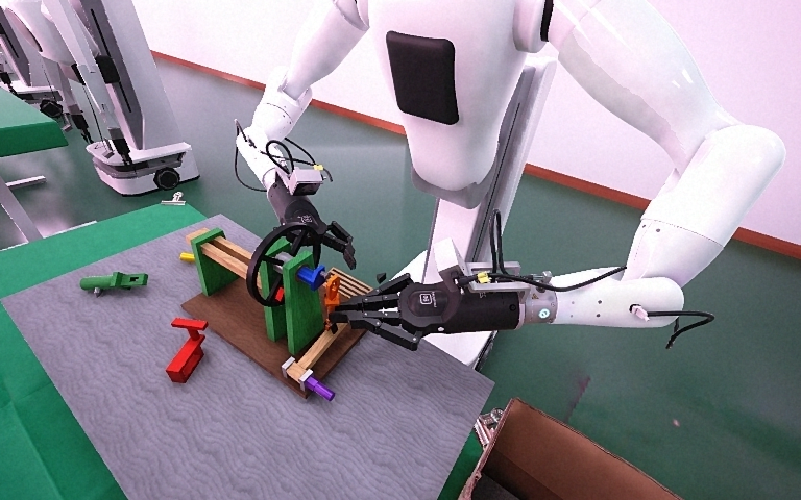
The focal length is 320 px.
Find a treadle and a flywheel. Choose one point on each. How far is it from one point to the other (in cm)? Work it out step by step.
Treadle: at (295, 373), depth ≈ 42.7 cm
Flywheel: at (267, 302), depth ≈ 40.8 cm
Difference across the image ≈ 10.1 cm
Depth difference = 42.7 − 40.8 = 1.9 cm
Total distance = √(difference across the image² + depth difference²) = √(10.1² + 1.9²) = 10.3 cm
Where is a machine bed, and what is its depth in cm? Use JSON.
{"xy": [210, 249], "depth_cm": 49.2}
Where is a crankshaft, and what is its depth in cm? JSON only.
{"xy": [320, 273], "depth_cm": 39.7}
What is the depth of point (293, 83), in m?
0.804
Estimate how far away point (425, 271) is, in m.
1.309
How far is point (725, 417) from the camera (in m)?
1.392
